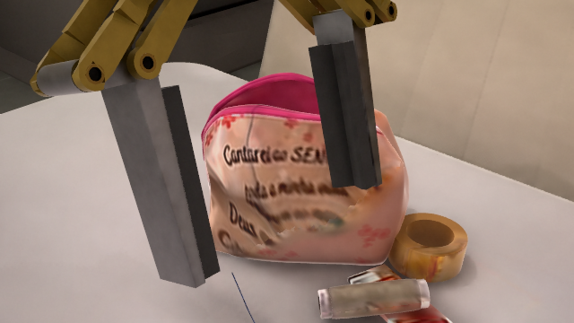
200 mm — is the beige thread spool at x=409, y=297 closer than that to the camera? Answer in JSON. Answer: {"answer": false}
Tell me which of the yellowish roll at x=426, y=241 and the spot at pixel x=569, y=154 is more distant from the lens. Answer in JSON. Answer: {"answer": "spot at pixel x=569, y=154"}
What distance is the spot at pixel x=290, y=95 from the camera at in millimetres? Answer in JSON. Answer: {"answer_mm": 403}
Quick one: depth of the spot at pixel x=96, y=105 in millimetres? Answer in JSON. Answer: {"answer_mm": 549}
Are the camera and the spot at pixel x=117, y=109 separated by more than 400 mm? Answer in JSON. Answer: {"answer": false}
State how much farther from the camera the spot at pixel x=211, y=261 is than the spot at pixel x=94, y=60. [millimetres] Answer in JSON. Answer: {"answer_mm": 40}
